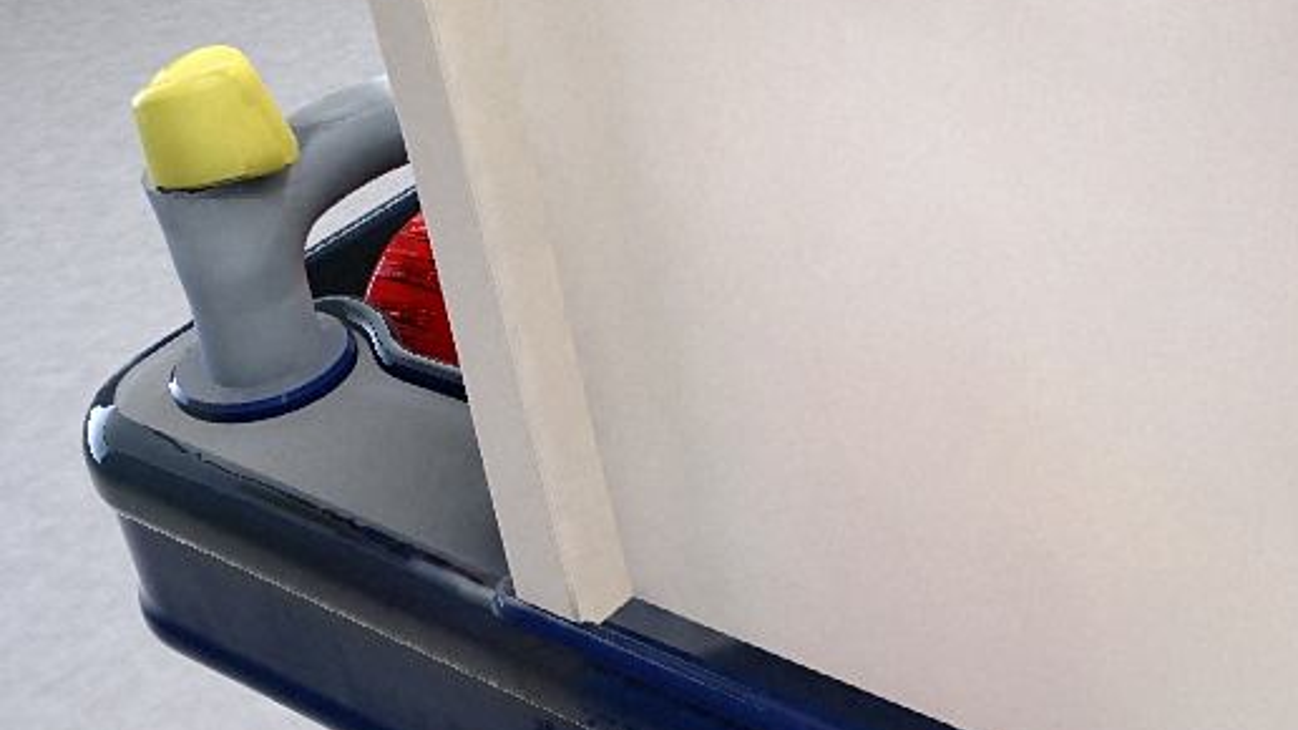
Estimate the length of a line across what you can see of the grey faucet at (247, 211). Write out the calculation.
Actual span ≈ 3.8 cm
Edges: (163, 235), (384, 175)
Span in the image = √((384 - 163)² + (235 - 175)²) = 229 px
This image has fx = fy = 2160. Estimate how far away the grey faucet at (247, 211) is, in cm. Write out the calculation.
Distance = focal length · actual span / span in the image = 2160 · 3.8 / 229 = 35.8 cm
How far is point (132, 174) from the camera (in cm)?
170.8
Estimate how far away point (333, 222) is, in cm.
159.4
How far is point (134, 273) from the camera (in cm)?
156.8
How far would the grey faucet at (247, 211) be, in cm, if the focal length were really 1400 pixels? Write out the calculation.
Distance = focal length · actual span / span in the image = 1400 · 3.8 / 229 = 23.2 cm
